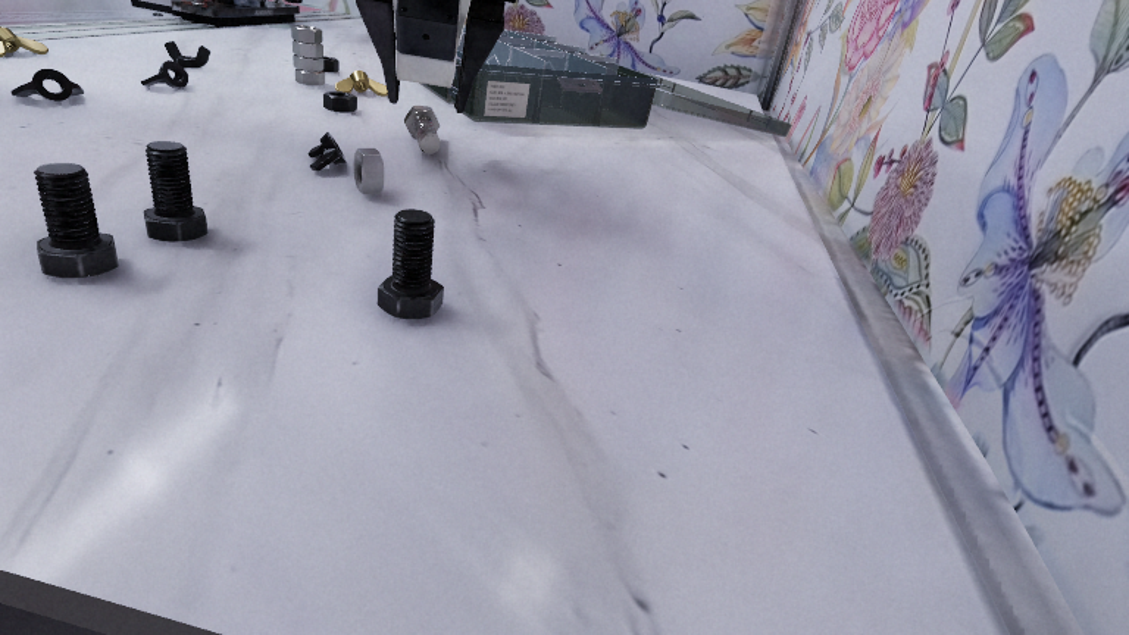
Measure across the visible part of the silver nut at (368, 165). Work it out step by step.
Real size ≈ 2.5 cm
Edges: (368, 148), (368, 193)
Size in the image = 193 - 148 = 45 px
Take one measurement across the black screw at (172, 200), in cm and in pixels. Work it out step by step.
Real size ≈ 4.3 cm
Edges: (162, 141), (179, 242)
Size in the image = √((179 - 162)² + (242 - 141)²) = 102 px
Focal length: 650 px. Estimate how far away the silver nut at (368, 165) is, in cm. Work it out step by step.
Distance = focal length × real size / size in the image = 650 × 2.5 / 45 = 36.1 cm
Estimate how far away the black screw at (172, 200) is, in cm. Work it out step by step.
Distance = focal length × real size / size in the image = 650 × 4.3 / 102 = 27.4 cm
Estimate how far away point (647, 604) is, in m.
0.156
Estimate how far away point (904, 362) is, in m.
0.341
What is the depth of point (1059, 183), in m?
0.284
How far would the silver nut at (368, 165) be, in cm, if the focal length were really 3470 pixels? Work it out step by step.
Distance = focal length × real size / size in the image = 3470 × 2.5 / 45 = 192.8 cm
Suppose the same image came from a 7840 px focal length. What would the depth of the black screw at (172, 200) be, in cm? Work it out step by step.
Distance = focal length × real size / size in the image = 7840 × 4.3 / 102 = 330.5 cm
